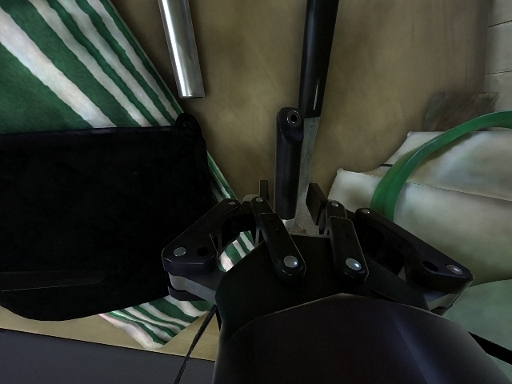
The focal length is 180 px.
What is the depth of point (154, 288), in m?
0.17
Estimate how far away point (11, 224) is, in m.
0.12
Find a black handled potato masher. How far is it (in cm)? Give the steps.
Position in the image: (289, 118)
Edges: (275, 169), (300, 169)
Apparent size = 300 - 275 = 25 px
Real size: about 2.6 cm
Distance from the camera = focal length * real size / apparent size = 180 * 2.6 / 25 = 18.7 cm
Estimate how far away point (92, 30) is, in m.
0.10
